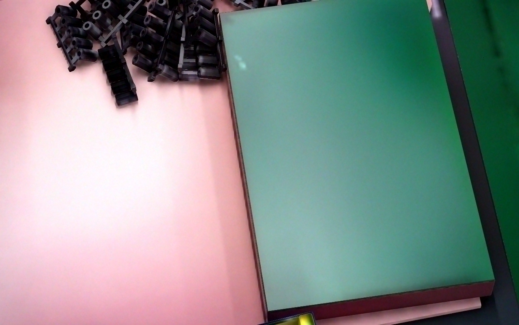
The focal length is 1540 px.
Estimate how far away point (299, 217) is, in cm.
97.7
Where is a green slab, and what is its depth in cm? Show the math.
Pixel: (354, 99)
Edge pixels: (242, 172), (459, 137)
Apparent size = √((459 - 242)² + (172 - 137)²) = 220 px
Actual size ≈ 14.4 cm
Depth = focal length · actual size / apparent size = 1540 · 14.4 / 220 = 100.8 cm
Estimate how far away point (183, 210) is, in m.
1.01
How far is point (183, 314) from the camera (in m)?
0.97
